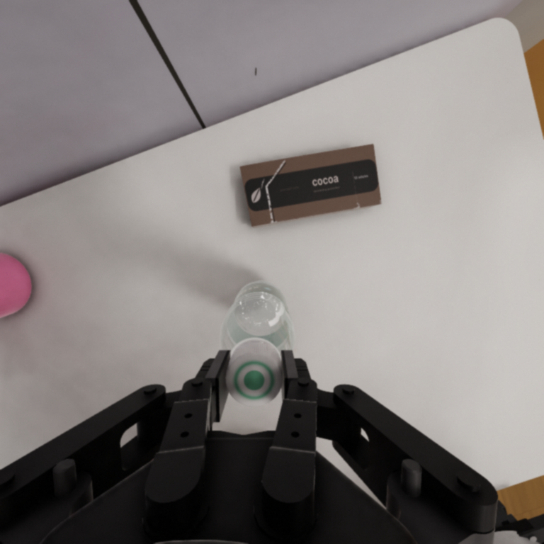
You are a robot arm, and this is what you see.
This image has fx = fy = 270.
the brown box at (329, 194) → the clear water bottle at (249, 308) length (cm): 18.0
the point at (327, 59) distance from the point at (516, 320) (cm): 40.0
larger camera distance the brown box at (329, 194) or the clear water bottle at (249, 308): brown box
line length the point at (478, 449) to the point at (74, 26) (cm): 61.1
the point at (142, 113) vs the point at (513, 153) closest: point at (142, 113)
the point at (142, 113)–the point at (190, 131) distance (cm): 7.8
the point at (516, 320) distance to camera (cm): 36.3
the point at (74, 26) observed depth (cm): 16.5
